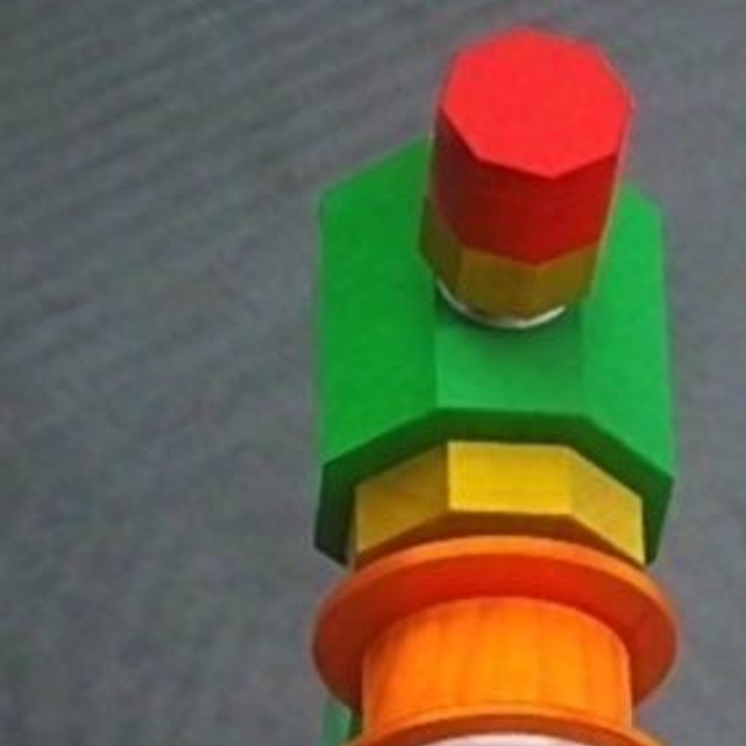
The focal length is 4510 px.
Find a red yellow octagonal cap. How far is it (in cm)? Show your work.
Pixel: (502, 254)
Edges: (495, 314), (549, 35)
Size in the image = sqrt((549 - 495)^2 + (314 - 35)^2) = 284 px
Physical size: about 2.5 cm
Distance from the camera = focal length * physical size / size in the image = 4510 * 2.5 / 284 = 39.7 cm
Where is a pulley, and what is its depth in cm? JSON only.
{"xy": [475, 699], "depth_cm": 39.3}
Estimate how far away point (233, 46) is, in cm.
64.8
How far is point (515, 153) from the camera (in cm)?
38.8
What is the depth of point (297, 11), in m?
0.653
